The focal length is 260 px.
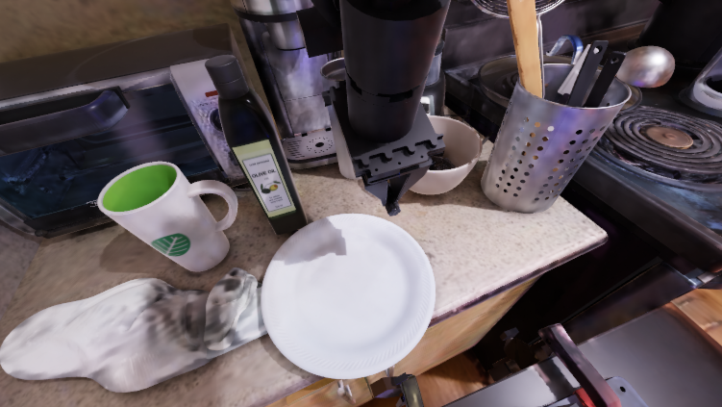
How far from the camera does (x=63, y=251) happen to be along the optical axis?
0.435 metres

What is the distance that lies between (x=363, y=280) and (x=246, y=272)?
0.541ft

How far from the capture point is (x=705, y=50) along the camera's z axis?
56.2 centimetres

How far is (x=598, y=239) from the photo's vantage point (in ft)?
1.238

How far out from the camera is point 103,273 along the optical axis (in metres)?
0.401

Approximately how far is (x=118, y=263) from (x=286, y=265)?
0.278 m

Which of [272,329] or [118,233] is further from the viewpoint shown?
[118,233]

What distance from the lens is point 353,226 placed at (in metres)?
0.405

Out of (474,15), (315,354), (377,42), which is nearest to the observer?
(377,42)

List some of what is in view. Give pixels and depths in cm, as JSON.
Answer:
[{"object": "white plate", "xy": [344, 290], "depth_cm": 34.6}, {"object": "wooden spoon", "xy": [526, 28], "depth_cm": 29.7}, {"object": "metal utensil holder", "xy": [521, 104], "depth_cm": 32.4}, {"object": "white mug", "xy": [169, 217], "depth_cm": 30.2}, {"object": "black kitchen utensil", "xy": [586, 64], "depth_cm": 29.4}]

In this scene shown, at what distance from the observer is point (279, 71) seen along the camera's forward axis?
0.481 meters

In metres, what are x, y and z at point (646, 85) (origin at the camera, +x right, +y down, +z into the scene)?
(0.328, -0.135, 0.299)

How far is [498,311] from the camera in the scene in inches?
25.56

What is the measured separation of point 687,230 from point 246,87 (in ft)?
1.760

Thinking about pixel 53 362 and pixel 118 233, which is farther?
pixel 118 233

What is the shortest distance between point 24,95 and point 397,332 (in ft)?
1.790

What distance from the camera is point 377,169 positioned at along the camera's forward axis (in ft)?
0.713

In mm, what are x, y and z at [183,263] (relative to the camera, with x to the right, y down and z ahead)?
(-243, 82, 362)
